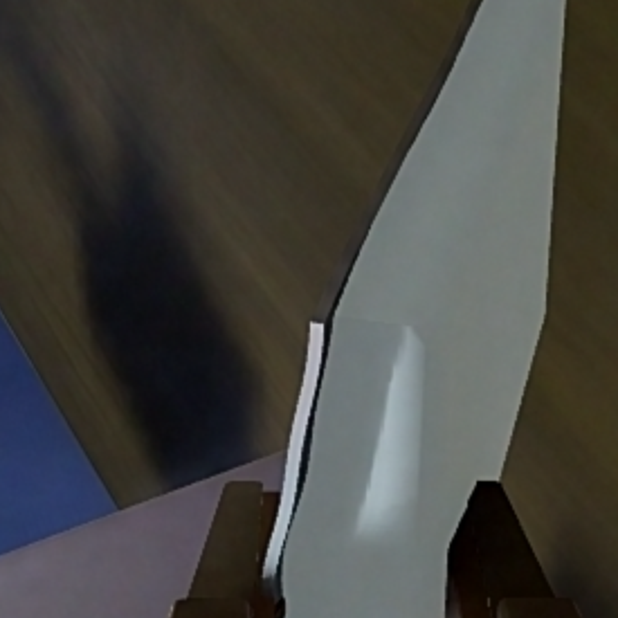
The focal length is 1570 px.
How far back from the lens is the spot at (387, 491)? Give it in cm. Answer: roughly 15.2 cm
Work out how far the spot at (288, 277) is from the spot at (221, 41). Give it in cm. Answer: roughly 6.2 cm
Find the depth of the spot at (288, 277). Give it in cm. Answer: roughly 40.2 cm
What's the depth to the spot at (378, 412)? Give it in cm. Answer: roughly 14.7 cm
